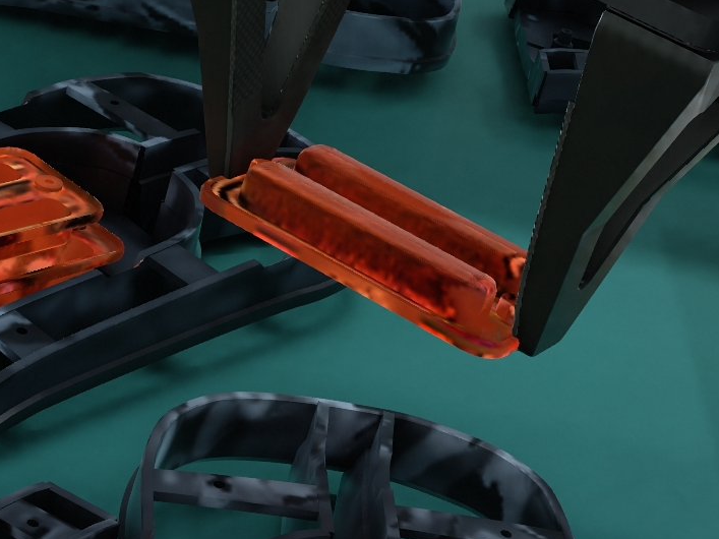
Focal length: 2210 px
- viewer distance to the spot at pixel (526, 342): 40.4 centimetres
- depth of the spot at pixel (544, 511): 48.6 centimetres
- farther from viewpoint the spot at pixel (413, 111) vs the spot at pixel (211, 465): the spot at pixel (413, 111)
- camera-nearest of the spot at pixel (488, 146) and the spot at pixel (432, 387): the spot at pixel (432, 387)
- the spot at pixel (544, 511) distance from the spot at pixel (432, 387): 9.0 centimetres
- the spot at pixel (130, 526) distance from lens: 45.2 centimetres
